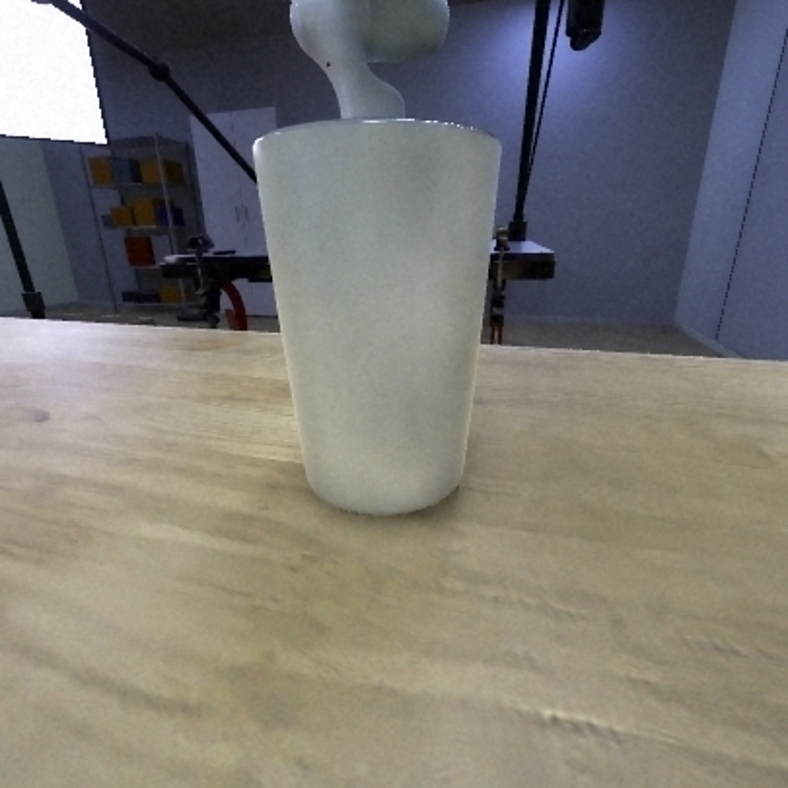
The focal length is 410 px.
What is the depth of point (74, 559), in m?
0.134
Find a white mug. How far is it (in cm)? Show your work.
Pixel: (403, 366)
Edges: (377, 116), (377, 515)
Span in pixels = 515 - 116 = 399 px
Physical span: about 12.5 cm
Distance = focal length * physical span / span in pixels = 410 * 12.5 / 399 = 12.8 cm
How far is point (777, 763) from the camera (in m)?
0.080
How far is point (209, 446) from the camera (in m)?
0.206
